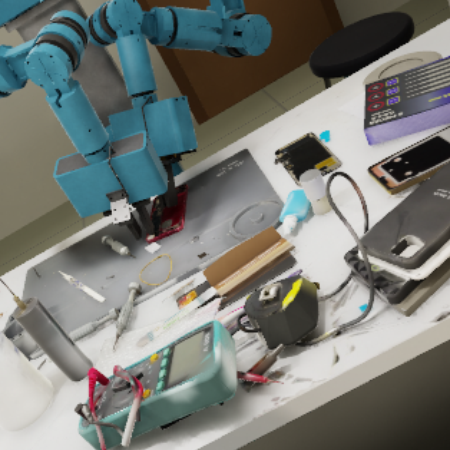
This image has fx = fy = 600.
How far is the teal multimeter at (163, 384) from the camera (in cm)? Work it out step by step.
True size ≈ 17.3 cm
Opposite edges: (78, 419), (236, 355)
Size in pixels = sqrt((236 - 78)^2 + (419 - 355)^2) = 170 px
Distance from the camera = focal length * true size / size in pixels = 600 * 17.3 / 170 = 61.1 cm
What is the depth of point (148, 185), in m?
0.854
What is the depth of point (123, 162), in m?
0.824
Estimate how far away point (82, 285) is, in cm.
92.2
